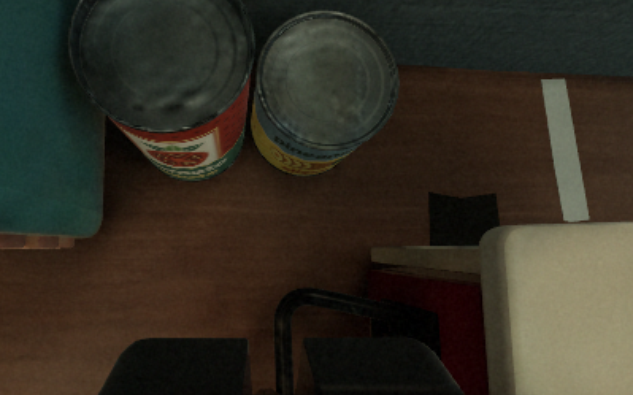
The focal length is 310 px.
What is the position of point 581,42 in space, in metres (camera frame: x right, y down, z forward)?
(0.141, -0.086, 0.223)

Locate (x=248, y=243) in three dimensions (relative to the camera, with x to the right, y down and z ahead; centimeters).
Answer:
(-4.3, 2.8, 17.6)

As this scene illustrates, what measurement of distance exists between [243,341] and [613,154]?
286 mm

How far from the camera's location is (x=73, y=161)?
10.2 centimetres

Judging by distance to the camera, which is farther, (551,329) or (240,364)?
(551,329)

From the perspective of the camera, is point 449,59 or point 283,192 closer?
point 283,192

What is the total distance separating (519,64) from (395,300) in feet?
0.585

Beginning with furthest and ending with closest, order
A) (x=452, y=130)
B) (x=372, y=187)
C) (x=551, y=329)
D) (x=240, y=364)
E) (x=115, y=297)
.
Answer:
(x=452, y=130) → (x=372, y=187) → (x=115, y=297) → (x=551, y=329) → (x=240, y=364)

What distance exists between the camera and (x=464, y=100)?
229 millimetres

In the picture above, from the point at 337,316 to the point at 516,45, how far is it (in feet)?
0.620

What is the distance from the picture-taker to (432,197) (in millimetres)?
212

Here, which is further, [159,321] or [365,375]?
[159,321]

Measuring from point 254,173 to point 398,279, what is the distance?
0.097 m

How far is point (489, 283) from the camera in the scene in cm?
10.1

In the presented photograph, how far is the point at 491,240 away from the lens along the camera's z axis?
103 mm

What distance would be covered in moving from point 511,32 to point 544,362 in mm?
177

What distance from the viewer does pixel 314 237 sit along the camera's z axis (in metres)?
0.187

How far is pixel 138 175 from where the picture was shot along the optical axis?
0.164m

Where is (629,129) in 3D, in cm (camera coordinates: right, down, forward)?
(19.3, -4.1, 25.7)

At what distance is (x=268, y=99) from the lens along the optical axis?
0.138 meters

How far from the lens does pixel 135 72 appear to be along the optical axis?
0.100 m

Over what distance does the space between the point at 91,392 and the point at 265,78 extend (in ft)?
0.616

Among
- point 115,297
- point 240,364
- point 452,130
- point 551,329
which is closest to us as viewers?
point 240,364
